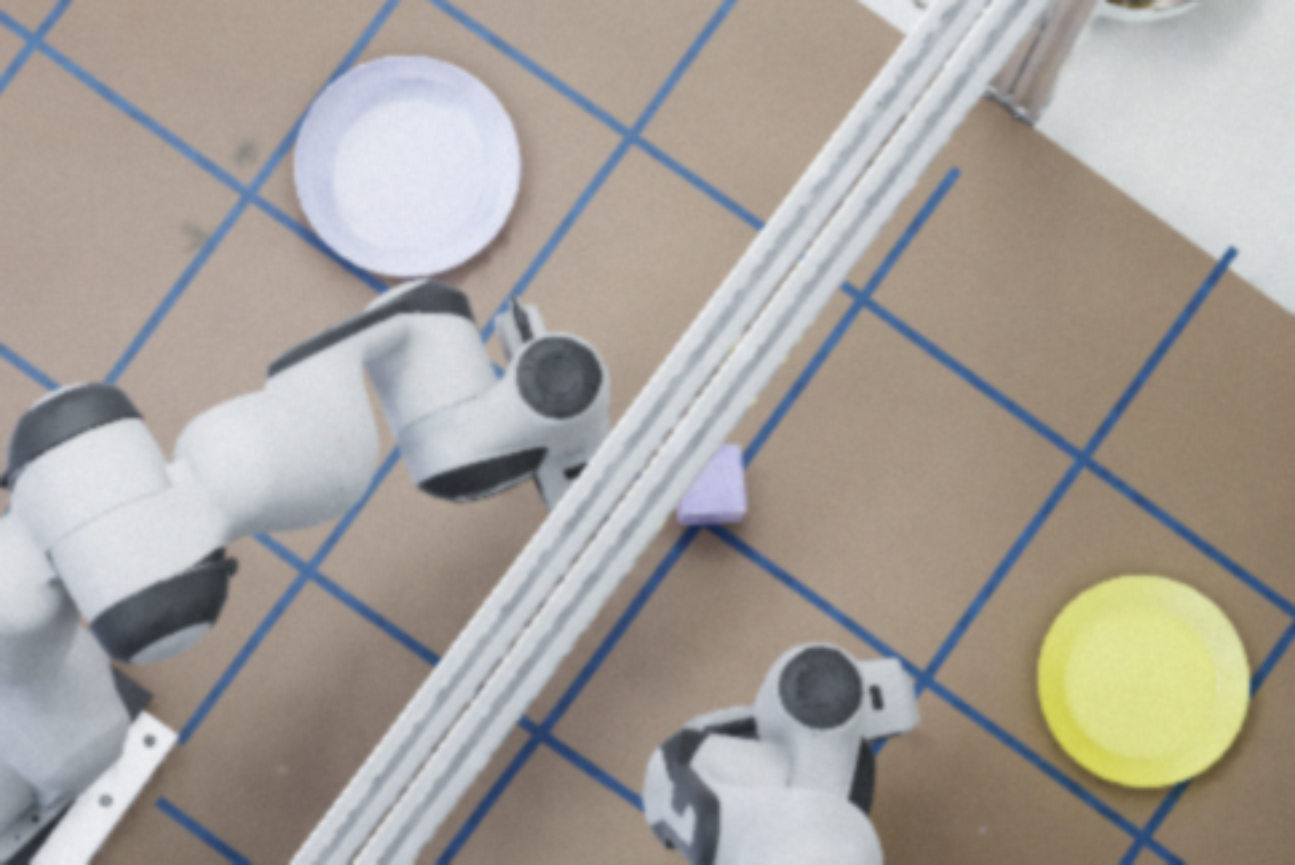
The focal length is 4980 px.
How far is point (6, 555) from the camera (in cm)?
376.6
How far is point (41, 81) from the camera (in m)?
4.515
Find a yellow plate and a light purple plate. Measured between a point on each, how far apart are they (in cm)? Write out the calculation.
Yellow plate: at (1130, 694), depth ≈ 440.7 cm
Light purple plate: at (397, 196), depth ≈ 449.3 cm
Offset across the image ≈ 78.5 cm
Depth offset = 449.3 - 440.7 = 8.6 cm
Distance = √(offset across the image² + depth offset²) = √(78.5² + 8.6²) = 79.0 cm
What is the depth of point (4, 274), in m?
4.479
